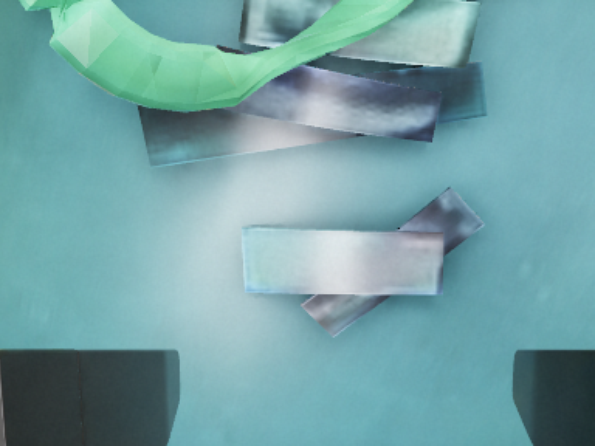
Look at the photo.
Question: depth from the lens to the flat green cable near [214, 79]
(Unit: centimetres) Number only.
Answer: 16.5

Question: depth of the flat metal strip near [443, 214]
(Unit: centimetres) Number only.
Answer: 21.7

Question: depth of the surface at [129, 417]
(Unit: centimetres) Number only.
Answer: 12.4

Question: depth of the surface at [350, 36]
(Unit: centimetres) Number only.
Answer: 18.7

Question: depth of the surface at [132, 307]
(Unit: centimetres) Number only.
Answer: 22.9

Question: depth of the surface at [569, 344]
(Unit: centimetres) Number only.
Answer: 23.2

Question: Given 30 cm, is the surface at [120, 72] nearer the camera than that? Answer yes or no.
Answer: Yes

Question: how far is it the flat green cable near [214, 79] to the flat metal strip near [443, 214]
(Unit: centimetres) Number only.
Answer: 8.3

